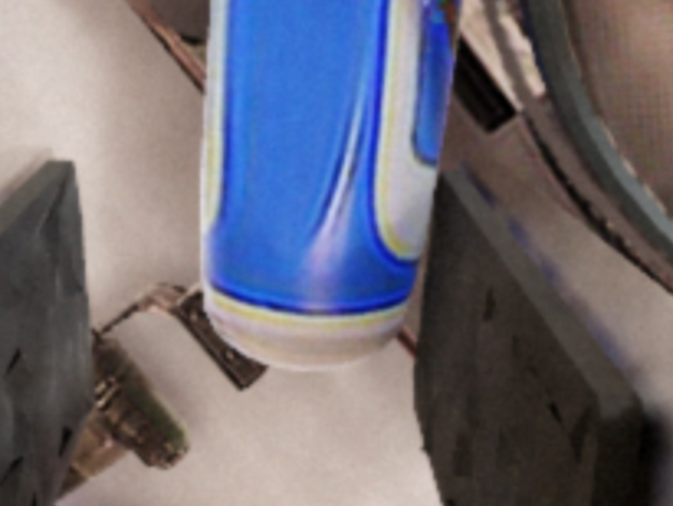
Estimate how far from the lens the spot at (536, 211) is.
1) 6.3cm
2) 12.2cm
=> 1
Guess how far the spot at (326, 11) is from the lens.
1) 6.6cm
2) 12.3cm
=> 1
Less than 5cm between the lens and the spot at (576, 96)?
1) Yes
2) No
=> 2
What's the depth of the spot at (234, 70) in this frame?
1) 7.0cm
2) 13.9cm
3) 1.8cm
4) 3.6cm
=> 1
Estimate depth: the spot at (224, 307).
1) 7.7cm
2) 26.5cm
3) 14.3cm
=> 1
Give an estimate of the distance between the spot at (549, 41) and the spot at (224, 307).
1) 10.8cm
2) 6.1cm
3) 3.5cm
=> 3
